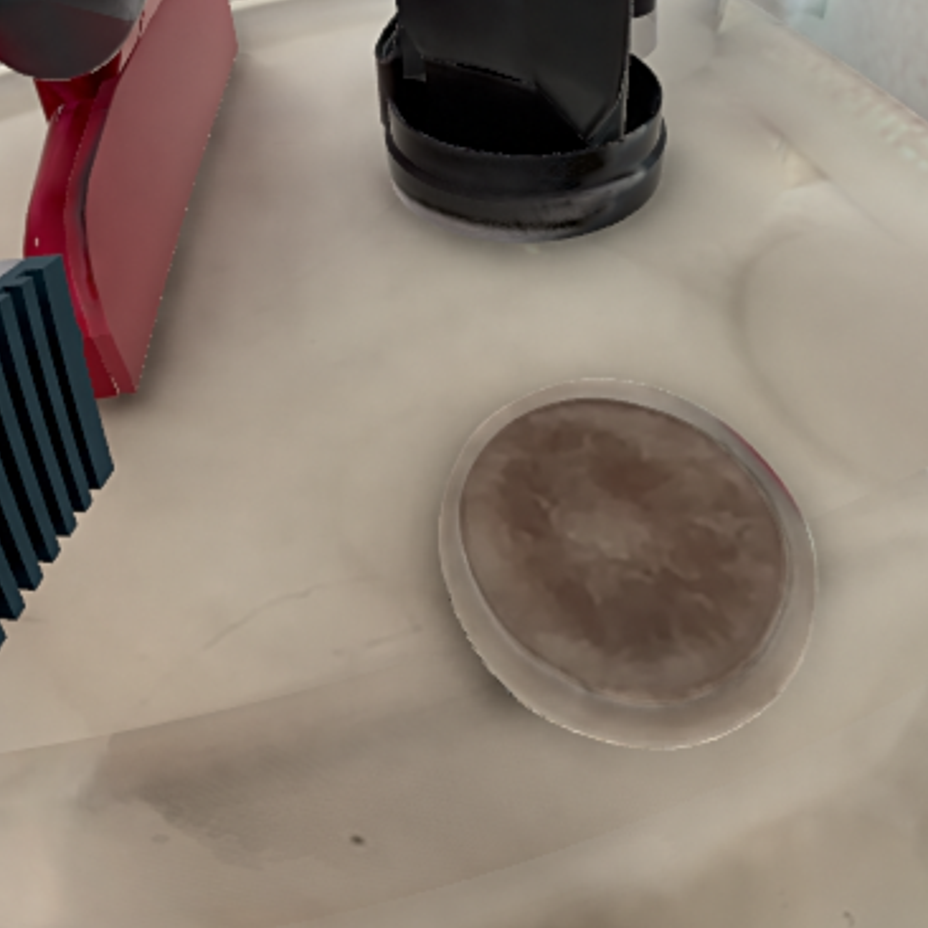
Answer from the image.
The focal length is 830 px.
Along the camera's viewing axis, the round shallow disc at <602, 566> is 17.3 centimeters out.
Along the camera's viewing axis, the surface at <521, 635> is 16.3 centimeters out.
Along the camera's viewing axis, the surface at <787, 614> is 16.8 centimeters out.
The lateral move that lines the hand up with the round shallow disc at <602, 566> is 2.1 centimeters right.
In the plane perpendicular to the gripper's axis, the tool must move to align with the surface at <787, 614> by 6.3 centimeters right and 9.2 centimeters down.
